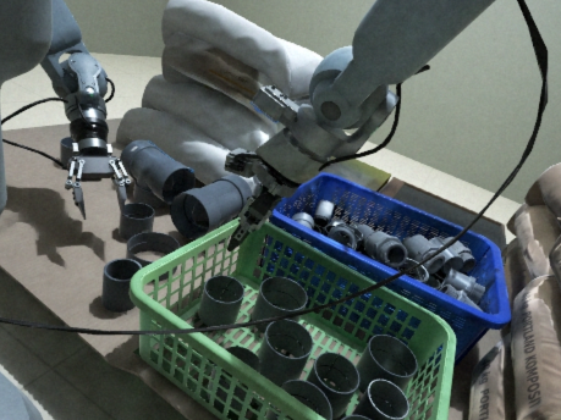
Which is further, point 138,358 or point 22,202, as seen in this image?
point 22,202

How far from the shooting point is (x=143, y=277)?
0.532 m

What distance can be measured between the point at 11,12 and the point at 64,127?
1.132 m

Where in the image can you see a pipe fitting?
(383, 247)

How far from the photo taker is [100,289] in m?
0.676

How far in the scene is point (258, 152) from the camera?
19.16 inches

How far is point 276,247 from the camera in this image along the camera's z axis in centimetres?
80.6

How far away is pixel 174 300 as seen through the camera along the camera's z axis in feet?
2.295

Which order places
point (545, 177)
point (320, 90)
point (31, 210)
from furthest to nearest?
point (545, 177), point (31, 210), point (320, 90)

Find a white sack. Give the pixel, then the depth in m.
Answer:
[246, 44], 0.964 m

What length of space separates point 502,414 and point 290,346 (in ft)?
1.110

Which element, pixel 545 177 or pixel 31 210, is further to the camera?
pixel 545 177

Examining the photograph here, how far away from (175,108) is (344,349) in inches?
33.98

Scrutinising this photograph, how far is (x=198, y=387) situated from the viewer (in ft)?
1.711

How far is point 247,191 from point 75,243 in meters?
0.393

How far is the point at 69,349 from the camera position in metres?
0.720

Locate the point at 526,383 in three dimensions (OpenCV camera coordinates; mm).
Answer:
(334, 237, 486)

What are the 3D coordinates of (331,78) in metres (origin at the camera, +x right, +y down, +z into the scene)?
(0.059, -0.151, 0.418)

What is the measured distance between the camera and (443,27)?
0.982ft
